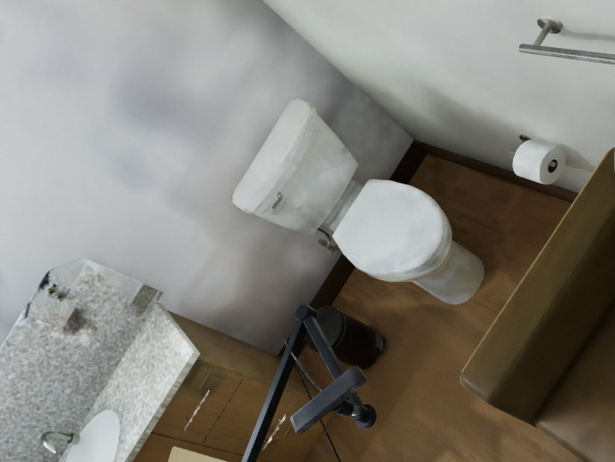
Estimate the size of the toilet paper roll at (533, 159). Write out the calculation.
Physical size ≈ 15.6 cm
Edges: (514, 153), (563, 169)
Size in the image = sqrt((563 - 514)^2 + (169 - 153)^2) = 52 px
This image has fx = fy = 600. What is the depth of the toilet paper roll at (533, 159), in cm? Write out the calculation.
Distance = focal length * physical size / size in the image = 600 * 15.6 / 52 = 180.0 cm
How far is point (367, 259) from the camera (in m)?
2.28
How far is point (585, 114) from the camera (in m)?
1.53
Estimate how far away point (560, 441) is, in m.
1.53
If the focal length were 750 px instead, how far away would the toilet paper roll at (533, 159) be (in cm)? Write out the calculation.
Distance = focal length * physical size / size in the image = 750 * 15.6 / 52 = 225.0 cm
